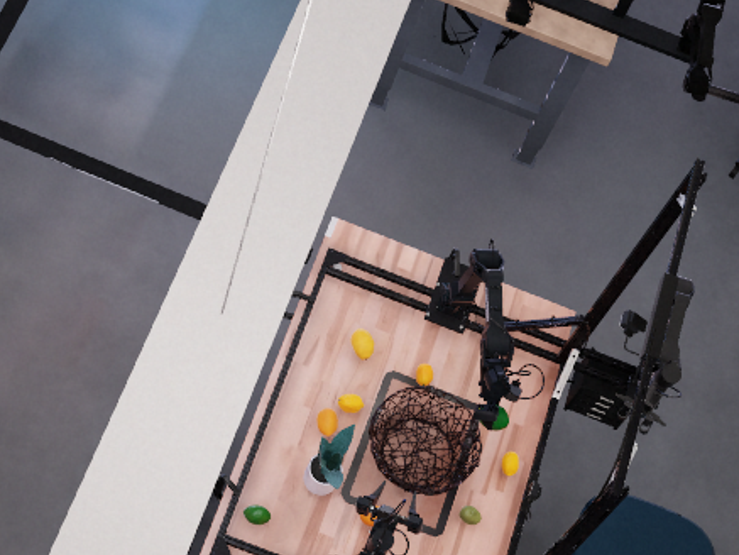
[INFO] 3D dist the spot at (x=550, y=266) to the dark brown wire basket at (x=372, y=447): 1.73 m
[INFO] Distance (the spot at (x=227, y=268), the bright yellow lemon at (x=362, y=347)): 2.00 m
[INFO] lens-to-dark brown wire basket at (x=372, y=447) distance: 4.27 m
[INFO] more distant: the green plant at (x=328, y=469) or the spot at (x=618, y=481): the green plant at (x=328, y=469)
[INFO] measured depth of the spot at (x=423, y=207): 5.81 m
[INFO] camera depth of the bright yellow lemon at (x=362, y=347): 4.48 m
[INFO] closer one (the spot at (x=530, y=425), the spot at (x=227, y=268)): the spot at (x=227, y=268)
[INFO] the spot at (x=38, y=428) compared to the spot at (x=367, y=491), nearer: the spot at (x=367, y=491)
